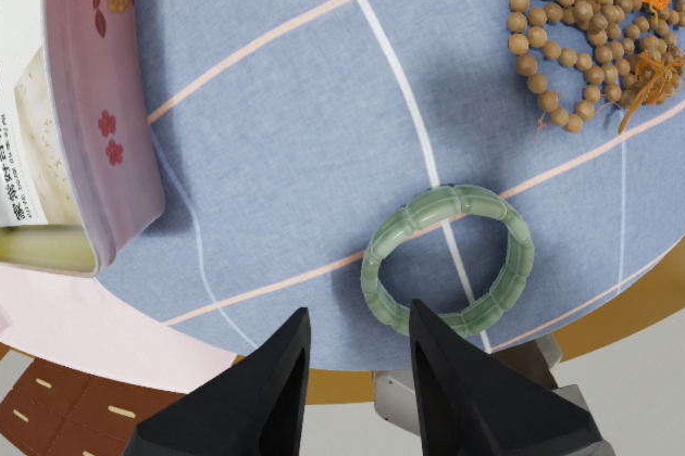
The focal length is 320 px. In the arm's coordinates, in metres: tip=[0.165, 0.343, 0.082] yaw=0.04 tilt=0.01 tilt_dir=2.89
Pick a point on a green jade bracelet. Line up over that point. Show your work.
Green jade bracelet: at (444, 209)
Where the gripper would land: (359, 273)
Gap right in the image: about 0.029 m
Gap up in the image: about 0.038 m
Image right, in the arm's axes = (cos(yaw), sin(yaw)) = (cos(0.04), sin(0.04)) = (0.999, 0.040)
Image up, in the arm's axes = (-sin(yaw), cos(yaw)) = (-0.040, 0.999)
Move = gap right * image right + gap up * image up = 0.029 * (0.999, 0.040) + 0.038 * (-0.040, 0.999) = (0.027, 0.039) m
New position = tip + move = (0.165, 0.343) + (0.027, 0.039) = (0.192, 0.382) m
Length of the move = sqrt(0.027^2 + 0.039^2) = 0.047 m
Already lined up (within 0.02 m)? 0.047 >= 0.02, so no
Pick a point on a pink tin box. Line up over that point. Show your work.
Pink tin box: at (123, 169)
Where the gripper would land: (359, 273)
Gap right in the image: about -0.085 m
Gap up in the image: about 0.057 m
Image right, in the arm's axes = (cos(yaw), sin(yaw)) = (cos(0.04), sin(0.04)) = (0.999, 0.040)
Image up, in the arm's axes = (-sin(yaw), cos(yaw)) = (-0.040, 0.999)
Move = gap right * image right + gap up * image up = -0.085 * (0.999, 0.040) + 0.057 * (-0.040, 0.999) = (-0.087, 0.054) m
New position = tip + move = (0.165, 0.343) + (-0.087, 0.054) = (0.078, 0.397) m
Length of the move = sqrt((-0.087)^2 + 0.054^2) = 0.102 m
Already lined up (within 0.02 m)? 0.102 >= 0.02, so no
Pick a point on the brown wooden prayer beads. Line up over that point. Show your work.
Brown wooden prayer beads: at (650, 58)
Where the gripper would land: (359, 273)
Gap right in the image: about 0.117 m
Gap up in the image: about 0.099 m
Image right, in the arm's axes = (cos(yaw), sin(yaw)) = (cos(0.04), sin(0.04)) = (0.999, 0.040)
Image up, in the arm's axes = (-sin(yaw), cos(yaw)) = (-0.040, 0.999)
Move = gap right * image right + gap up * image up = 0.117 * (0.999, 0.040) + 0.099 * (-0.040, 0.999) = (0.113, 0.104) m
New position = tip + move = (0.165, 0.343) + (0.113, 0.104) = (0.278, 0.447) m
Length of the move = sqrt(0.113^2 + 0.104^2) = 0.154 m
Already lined up (within 0.02 m)? 0.154 >= 0.02, so no
